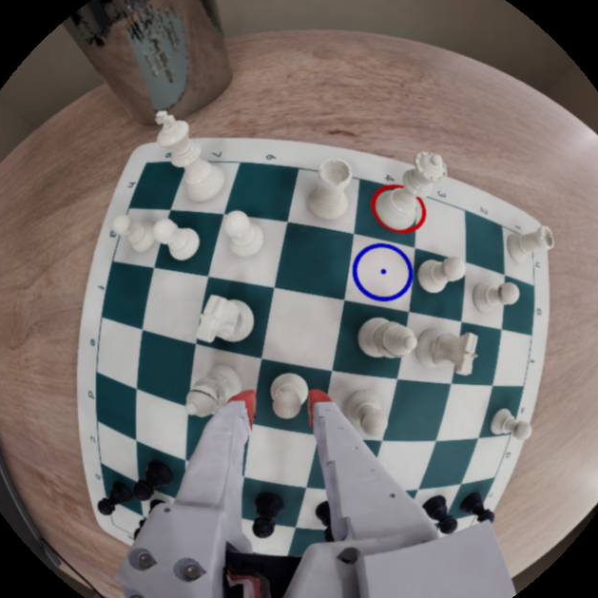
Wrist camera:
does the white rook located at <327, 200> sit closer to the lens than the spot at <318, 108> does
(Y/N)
Y
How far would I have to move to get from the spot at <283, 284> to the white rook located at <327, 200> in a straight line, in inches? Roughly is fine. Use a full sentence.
The estimated distance from the white rook located at <327, 200> to the spot at <283, 284> is 2 in.
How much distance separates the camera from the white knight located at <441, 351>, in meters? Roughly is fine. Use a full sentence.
The distance between the lens and the white knight located at <441, 351> is 0.11 m.
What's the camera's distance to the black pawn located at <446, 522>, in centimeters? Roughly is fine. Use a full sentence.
The black pawn located at <446, 522> lies at roughly 9 cm from the camera.
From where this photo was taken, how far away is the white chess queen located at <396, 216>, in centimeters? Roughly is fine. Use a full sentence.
The camera is separated from the white chess queen located at <396, 216> by 13 cm.
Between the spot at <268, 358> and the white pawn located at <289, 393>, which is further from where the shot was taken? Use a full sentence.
Depth comparison of the white pawn located at <289, 393> and the spot at <268, 358>: the farther is the spot at <268, 358>.
